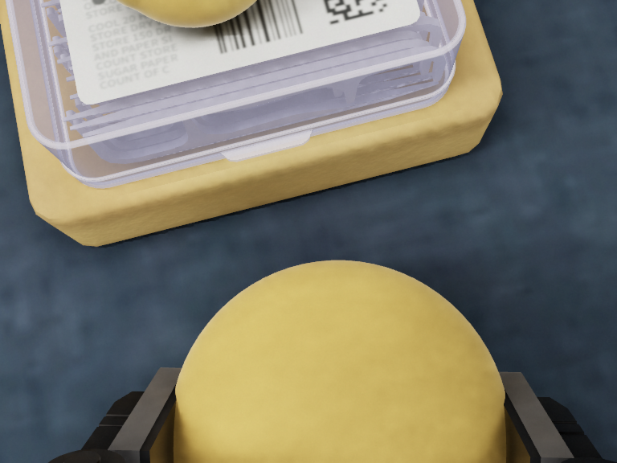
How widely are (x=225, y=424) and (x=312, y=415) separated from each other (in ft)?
0.050

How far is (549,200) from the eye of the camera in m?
0.190

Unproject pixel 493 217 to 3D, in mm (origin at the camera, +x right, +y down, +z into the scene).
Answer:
(47, -4, 190)

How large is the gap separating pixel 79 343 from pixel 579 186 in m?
0.133

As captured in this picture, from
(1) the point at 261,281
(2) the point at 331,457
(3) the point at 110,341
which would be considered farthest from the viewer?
(3) the point at 110,341

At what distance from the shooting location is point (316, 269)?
0.445 ft

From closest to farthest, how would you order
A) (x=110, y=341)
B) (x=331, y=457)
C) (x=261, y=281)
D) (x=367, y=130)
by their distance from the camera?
(x=331, y=457) → (x=261, y=281) → (x=367, y=130) → (x=110, y=341)

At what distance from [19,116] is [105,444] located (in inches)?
3.31

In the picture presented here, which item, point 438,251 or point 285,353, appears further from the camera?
point 438,251

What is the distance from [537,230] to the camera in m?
0.189

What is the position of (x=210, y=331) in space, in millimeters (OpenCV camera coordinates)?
(-18, 18, 134)

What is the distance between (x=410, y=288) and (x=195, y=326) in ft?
0.238

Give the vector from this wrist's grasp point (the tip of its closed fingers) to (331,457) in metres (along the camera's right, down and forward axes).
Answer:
(-0.003, -0.004, -0.038)

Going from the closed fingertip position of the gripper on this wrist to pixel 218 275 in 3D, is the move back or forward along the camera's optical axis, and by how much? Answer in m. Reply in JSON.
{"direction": "forward", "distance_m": 0.040}

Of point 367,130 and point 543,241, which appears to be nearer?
point 367,130

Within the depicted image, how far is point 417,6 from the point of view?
0.476 feet

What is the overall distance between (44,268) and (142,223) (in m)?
0.032

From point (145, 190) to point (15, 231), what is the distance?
0.165ft

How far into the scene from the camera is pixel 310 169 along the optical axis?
17.3 centimetres

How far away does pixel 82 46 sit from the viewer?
0.479 feet

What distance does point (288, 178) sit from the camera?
175 millimetres

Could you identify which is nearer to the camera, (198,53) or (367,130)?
(198,53)

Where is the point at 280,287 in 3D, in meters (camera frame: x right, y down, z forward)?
(-0.005, 0.010, 0.132)

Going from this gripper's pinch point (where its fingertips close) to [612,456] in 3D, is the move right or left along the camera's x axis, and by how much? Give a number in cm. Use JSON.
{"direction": "right", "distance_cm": 6.6}

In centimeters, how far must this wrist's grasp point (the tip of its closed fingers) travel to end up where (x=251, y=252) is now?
5.6

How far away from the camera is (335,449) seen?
0.112m

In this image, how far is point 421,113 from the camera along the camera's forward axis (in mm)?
167
